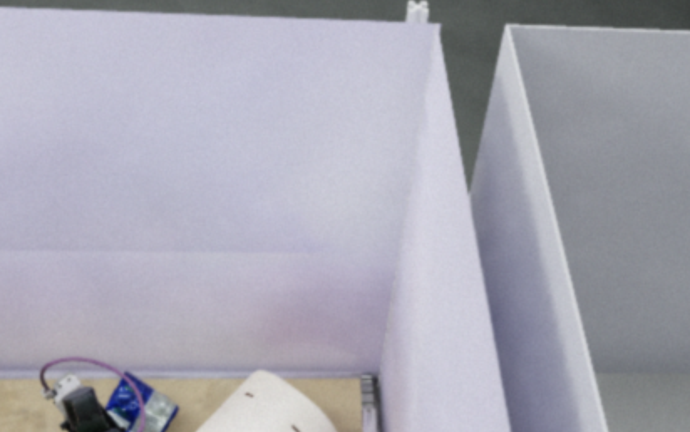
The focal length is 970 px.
Q1. closer one? the point at column 679, row 315 / the point at column 267, row 131
(A) the point at column 267, row 131
(B) the point at column 679, row 315
A1. A

Q2. What's the depth to the point at column 226, row 27?
(A) 1.49 meters
(B) 3.04 meters
A2. A

Q3. How far is the point at column 667, row 44 from where the picture was taken?
(A) 1.03 meters
(B) 1.52 meters
(C) 0.70 meters
(D) 0.47 meters
A3. B

Q4. Can you tell if the point at column 412, row 342 is closer to the camera than the point at column 310, row 320?
(A) No
(B) Yes
A4. B

